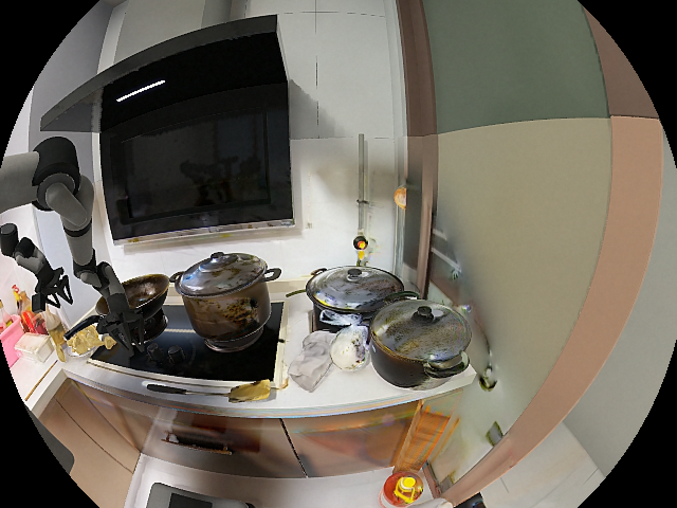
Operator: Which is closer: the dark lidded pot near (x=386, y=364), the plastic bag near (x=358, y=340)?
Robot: The dark lidded pot is nearer the lens.
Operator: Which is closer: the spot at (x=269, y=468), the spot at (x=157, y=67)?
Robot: The spot at (x=157, y=67) is nearer the lens.
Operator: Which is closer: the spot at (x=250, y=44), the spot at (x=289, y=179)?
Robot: The spot at (x=250, y=44) is nearer the lens.
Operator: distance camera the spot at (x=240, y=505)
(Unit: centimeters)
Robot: 50.6 centimeters or so.
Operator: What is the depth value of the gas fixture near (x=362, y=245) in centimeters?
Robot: Its depth is about 92.0 centimeters.
